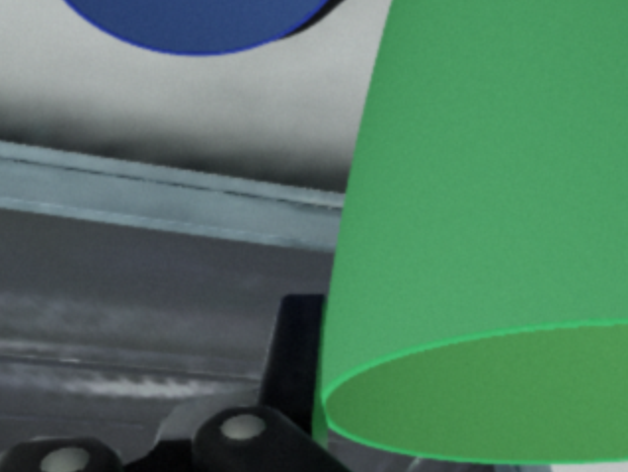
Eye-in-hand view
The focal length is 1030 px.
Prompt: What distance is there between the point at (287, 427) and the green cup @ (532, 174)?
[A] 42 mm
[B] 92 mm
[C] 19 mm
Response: A

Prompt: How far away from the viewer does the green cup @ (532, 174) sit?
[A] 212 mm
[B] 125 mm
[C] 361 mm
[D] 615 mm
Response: B

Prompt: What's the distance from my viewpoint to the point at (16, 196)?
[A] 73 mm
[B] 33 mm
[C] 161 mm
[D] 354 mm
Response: D

